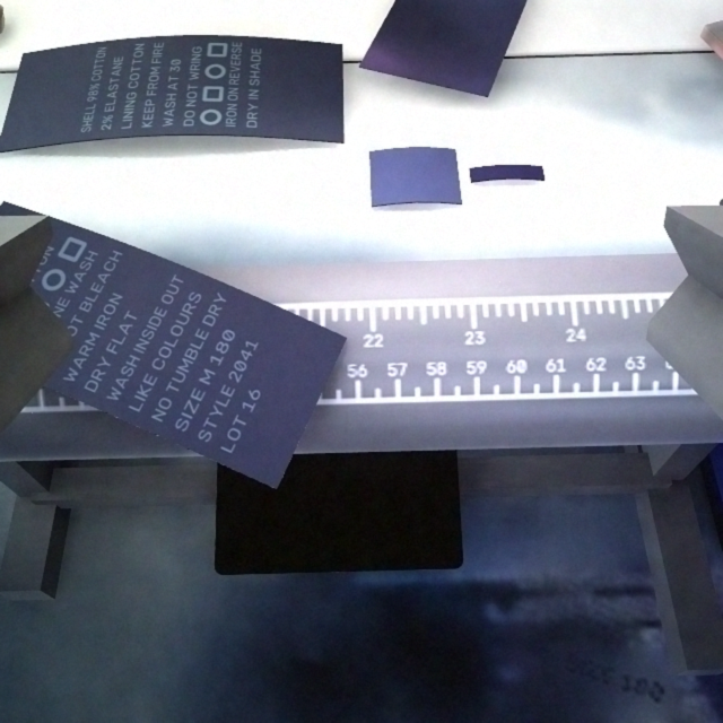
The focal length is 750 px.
Prompt: Quick one: depth of the narrow dark fabric scrap at pixel (503, 171)? Round it. Reply in plain English.
Response: The distance from the camera to the narrow dark fabric scrap at pixel (503, 171) comes out to 20 centimetres.

Prompt: Say how far the small navy fabric scrap at pixel (424, 166) is from the dark rectangular label at pixel (138, 316). Round it. Reply in plain English.
Response: A string stretched from the small navy fabric scrap at pixel (424, 166) to the dark rectangular label at pixel (138, 316) would measure 9 centimetres.

Prompt: The small navy fabric scrap at pixel (424, 166) — depth? Round it. Reply in plain English.
Response: Along the camera's viewing axis, the small navy fabric scrap at pixel (424, 166) is 20 centimetres out.

Prompt: Is the surface at (3, 236) or the dark rectangular label at pixel (138, 316) the nearer one? Reply in plain English.
Response: Of the surface at (3, 236) and the dark rectangular label at pixel (138, 316), the camera is closer to the surface at (3, 236).

Prompt: Find the distance between the surface at (486, 40) and the camera. Round it. Reply in plain English.
Response: The range from the camera to the surface at (486, 40) is 23 centimetres.

